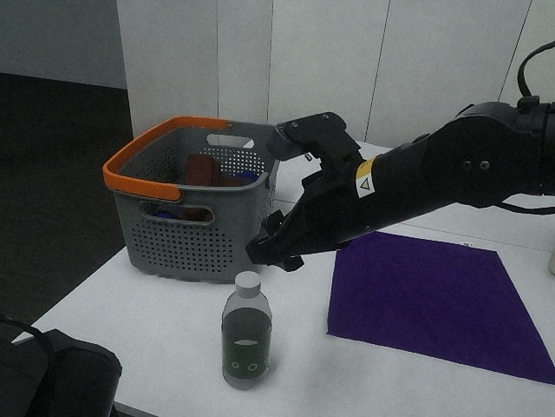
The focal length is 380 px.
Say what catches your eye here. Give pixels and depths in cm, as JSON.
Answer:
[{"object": "purple towel", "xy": [461, 304], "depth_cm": 64.9}, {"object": "bottle", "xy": [244, 310], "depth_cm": 43.0}, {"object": "grey perforated laundry basket", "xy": [169, 149], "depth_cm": 84.5}]

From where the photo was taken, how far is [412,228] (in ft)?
2.872

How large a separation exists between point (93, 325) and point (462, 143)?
1.821ft

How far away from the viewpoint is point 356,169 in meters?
0.313

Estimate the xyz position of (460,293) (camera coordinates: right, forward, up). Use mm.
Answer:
(329, 678, -152)

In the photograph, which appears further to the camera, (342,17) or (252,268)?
(342,17)

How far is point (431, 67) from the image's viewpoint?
1.290m

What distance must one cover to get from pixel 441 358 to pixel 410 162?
403mm

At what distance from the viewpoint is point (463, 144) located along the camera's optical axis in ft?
0.756

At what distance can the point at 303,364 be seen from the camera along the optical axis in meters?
0.525

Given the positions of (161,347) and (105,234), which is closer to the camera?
(161,347)

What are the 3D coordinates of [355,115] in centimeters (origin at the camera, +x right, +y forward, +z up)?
(29.6, 143.5, 35.2)

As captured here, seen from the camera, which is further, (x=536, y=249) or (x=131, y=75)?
(x=536, y=249)

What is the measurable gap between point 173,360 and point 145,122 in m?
0.526

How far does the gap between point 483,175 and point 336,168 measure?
0.112 m

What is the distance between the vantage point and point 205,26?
3.239 feet

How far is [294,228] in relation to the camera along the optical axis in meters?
0.328

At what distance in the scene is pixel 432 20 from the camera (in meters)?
1.230
